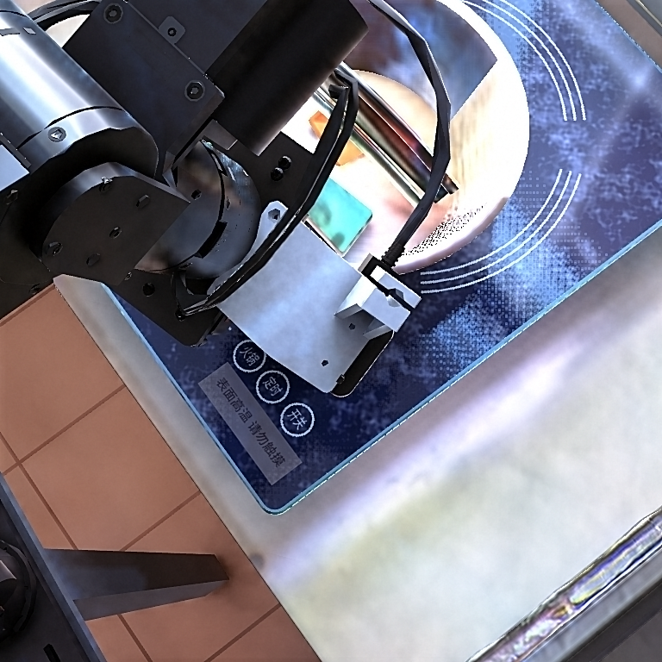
### How much distance separates the camera from the point at (542,609)? In millimeters, please. Answer in a sentence.
The point at (542,609) is at a depth of 566 mm.

### Given 100 mm, is the point at (75,101) nearer the camera than that? True or false?
False.

### distance camera the point at (246,188)
In millimeters, please. Answer in a sentence.
The point at (246,188) lies at roughly 384 mm from the camera.

### How far into the scene is the point at (2,554), counting from the camera? In millimeters, please. Answer in a sentence.
The depth of the point at (2,554) is 548 mm.

### What's the depth to the point at (384,201)? In millimeters, please. Answer in a sentence.
The range from the camera to the point at (384,201) is 560 mm.

